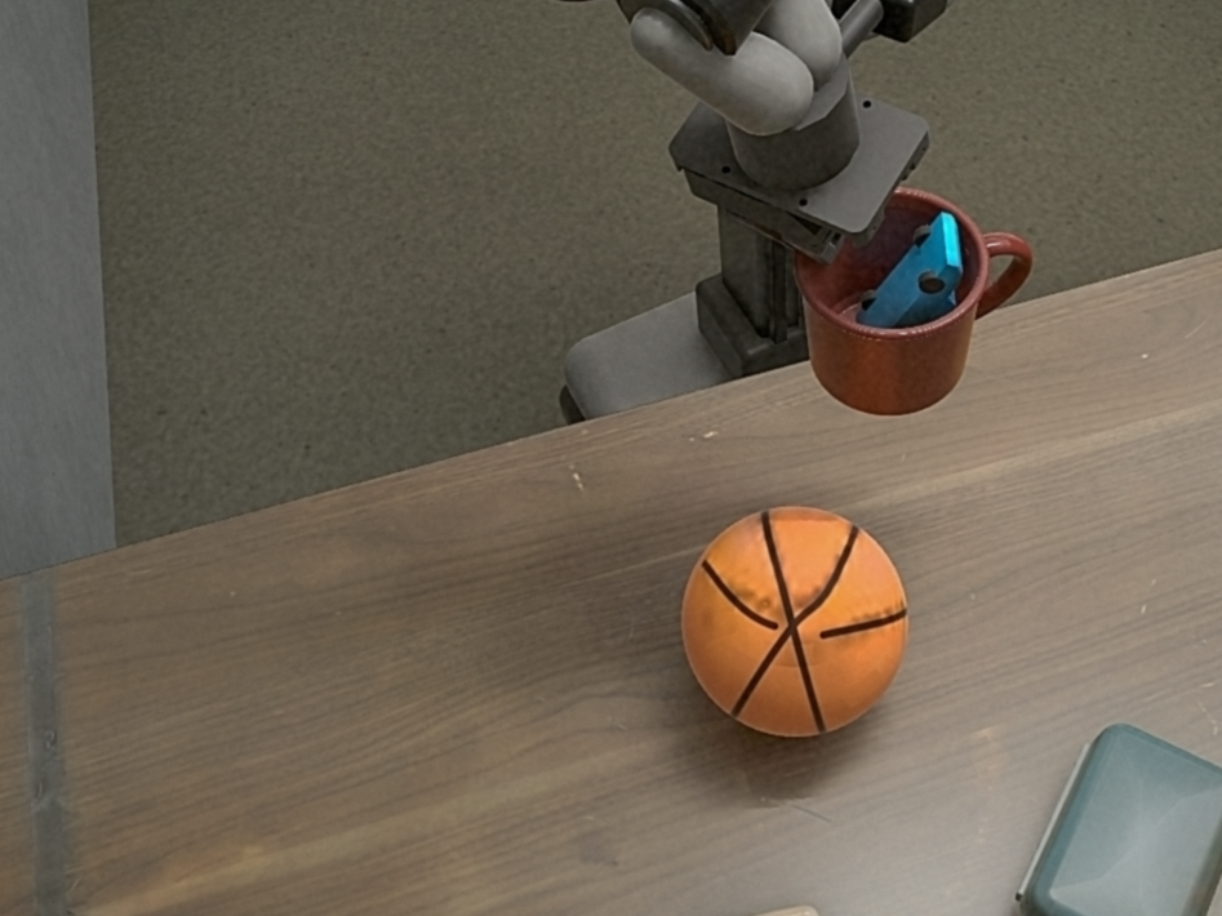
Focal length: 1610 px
The orange ball has a width of 11 cm.
As the crow flies, the teal case seen at (x=1158, y=862) to the orange ball seen at (x=754, y=645) is 21 cm.
The orange ball lies at roughly 78 cm from the camera.
